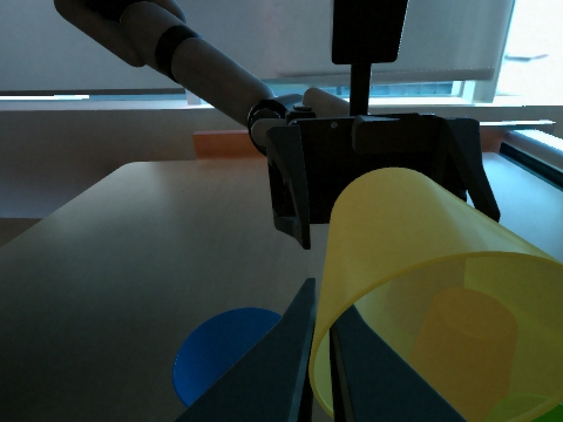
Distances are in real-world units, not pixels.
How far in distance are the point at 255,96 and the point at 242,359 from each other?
12.74 inches

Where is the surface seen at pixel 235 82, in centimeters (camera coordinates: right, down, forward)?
(-5.0, -14.0, 35.4)

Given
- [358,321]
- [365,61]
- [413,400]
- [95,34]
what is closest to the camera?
[413,400]

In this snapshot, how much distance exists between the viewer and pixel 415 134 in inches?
7.39

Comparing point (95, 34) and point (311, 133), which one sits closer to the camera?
point (311, 133)

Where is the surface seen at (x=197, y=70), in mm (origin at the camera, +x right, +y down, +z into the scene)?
(-92, -156, 366)

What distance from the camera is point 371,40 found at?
0.606 ft

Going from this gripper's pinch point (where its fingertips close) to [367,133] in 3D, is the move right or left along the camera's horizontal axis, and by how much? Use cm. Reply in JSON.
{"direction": "right", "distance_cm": 3.7}

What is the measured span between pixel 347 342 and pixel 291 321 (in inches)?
0.63

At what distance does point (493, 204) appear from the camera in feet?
0.430

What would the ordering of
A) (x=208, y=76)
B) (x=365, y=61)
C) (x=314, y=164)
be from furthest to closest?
(x=208, y=76) > (x=314, y=164) > (x=365, y=61)

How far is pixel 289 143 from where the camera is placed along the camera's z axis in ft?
0.571

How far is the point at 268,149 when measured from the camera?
189 mm

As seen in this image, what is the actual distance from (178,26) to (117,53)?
0.273 ft

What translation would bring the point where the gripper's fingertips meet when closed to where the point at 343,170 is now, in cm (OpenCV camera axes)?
(2.9, -5.8, 10.9)

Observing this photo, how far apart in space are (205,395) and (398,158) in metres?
0.199

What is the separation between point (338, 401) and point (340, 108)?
0.724ft

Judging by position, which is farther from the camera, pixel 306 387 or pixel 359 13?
pixel 359 13

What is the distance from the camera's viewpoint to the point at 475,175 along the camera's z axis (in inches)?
5.69

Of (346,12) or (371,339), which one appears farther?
(346,12)

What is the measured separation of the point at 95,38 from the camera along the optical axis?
0.400m

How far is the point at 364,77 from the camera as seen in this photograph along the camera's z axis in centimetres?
20.6

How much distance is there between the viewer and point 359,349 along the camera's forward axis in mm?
65

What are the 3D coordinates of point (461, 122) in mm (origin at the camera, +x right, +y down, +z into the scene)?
(103, -51, 175)

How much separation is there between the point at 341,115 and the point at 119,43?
0.304 meters

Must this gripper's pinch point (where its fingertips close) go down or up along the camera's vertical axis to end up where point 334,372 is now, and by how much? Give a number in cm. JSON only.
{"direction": "down", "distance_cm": 1.9}

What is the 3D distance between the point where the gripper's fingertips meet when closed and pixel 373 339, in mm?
46
